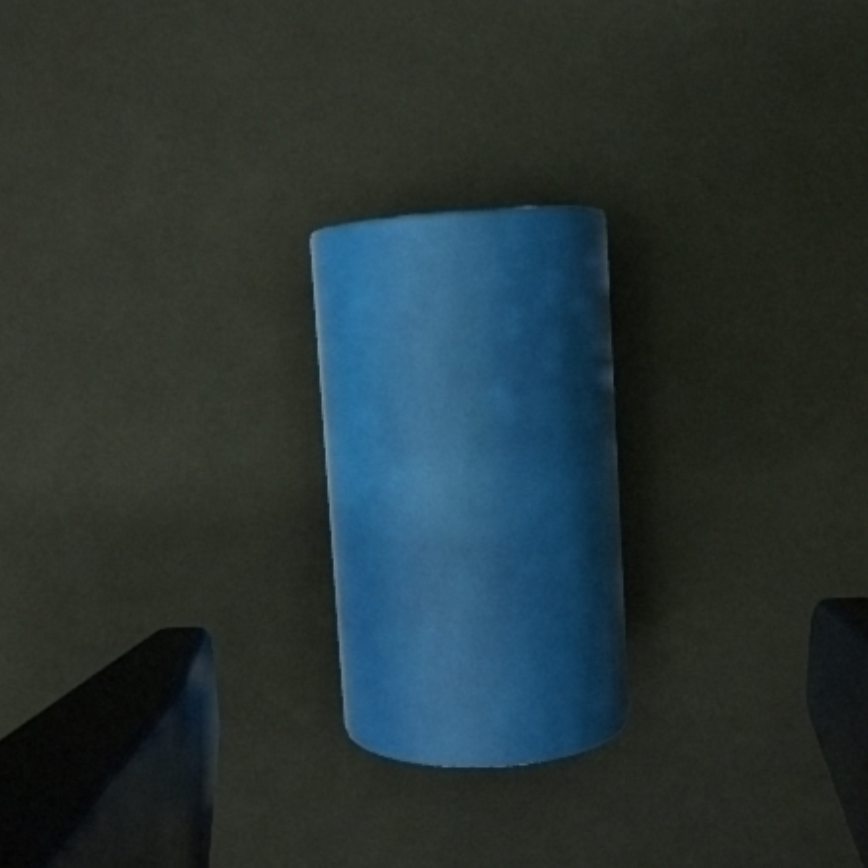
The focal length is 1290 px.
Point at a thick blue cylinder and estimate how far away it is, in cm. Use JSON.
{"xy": [531, 529], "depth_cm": 13.2}
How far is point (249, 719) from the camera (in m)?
0.17
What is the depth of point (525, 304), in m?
0.13
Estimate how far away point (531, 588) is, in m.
0.13
